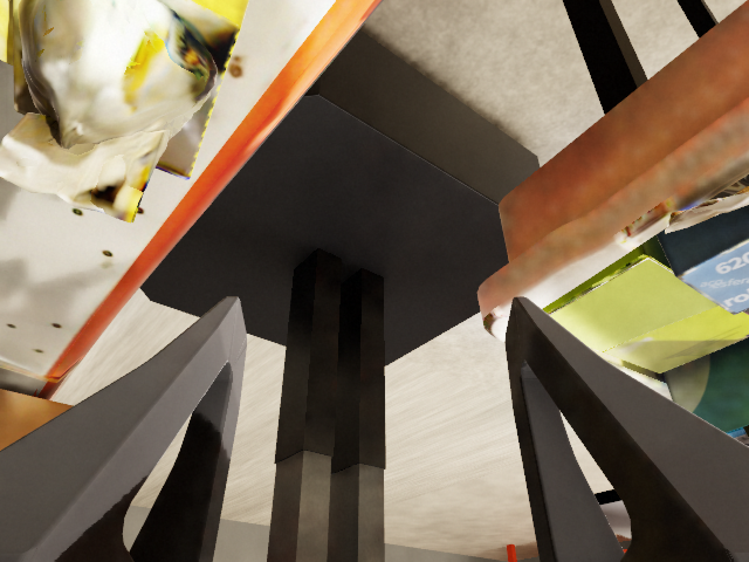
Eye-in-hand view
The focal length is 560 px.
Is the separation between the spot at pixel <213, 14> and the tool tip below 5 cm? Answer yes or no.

no

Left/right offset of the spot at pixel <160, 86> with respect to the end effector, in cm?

4.7 cm to the left

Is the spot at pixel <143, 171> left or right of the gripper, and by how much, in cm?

5.6 cm to the left

